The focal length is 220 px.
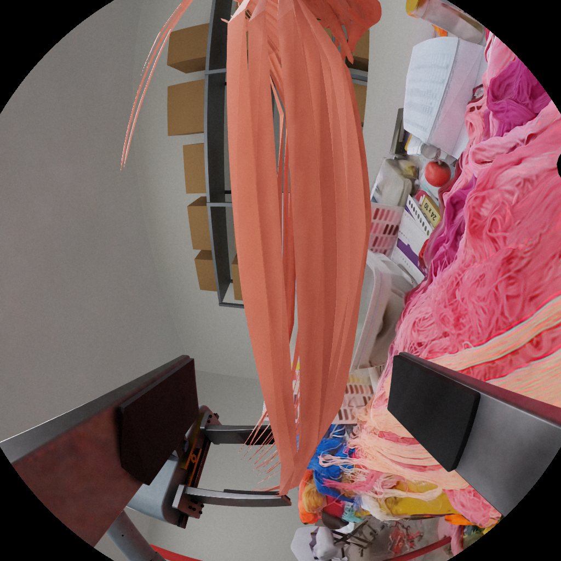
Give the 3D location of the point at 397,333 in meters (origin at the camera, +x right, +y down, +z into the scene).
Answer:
(0.223, 0.101, 0.380)

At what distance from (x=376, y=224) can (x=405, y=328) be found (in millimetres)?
288

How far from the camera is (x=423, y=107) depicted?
0.798ft

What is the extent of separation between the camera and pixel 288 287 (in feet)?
0.493

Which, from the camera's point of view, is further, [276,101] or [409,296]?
[409,296]

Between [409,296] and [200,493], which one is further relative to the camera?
[409,296]

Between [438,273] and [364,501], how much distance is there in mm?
599

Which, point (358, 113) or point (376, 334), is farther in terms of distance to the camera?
point (376, 334)

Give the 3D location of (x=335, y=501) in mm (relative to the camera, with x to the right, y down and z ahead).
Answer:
(160, 641, 414)

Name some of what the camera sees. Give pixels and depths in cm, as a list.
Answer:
- printed white sheet (424, 78): 21.2 cm
- pack (415, 235): 41.1 cm
- large orange thread skein (318, 208): 3.8 cm
- blue skein (318, 477): 45.6 cm

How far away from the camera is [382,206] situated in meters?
0.464

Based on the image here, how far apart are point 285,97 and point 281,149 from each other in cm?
12.5

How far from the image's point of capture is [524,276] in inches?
3.94

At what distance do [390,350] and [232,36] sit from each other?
449 millimetres

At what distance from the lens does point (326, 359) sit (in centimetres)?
5.9

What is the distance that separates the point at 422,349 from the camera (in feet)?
0.826

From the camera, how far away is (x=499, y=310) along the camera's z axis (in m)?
0.117

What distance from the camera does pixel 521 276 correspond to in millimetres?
101
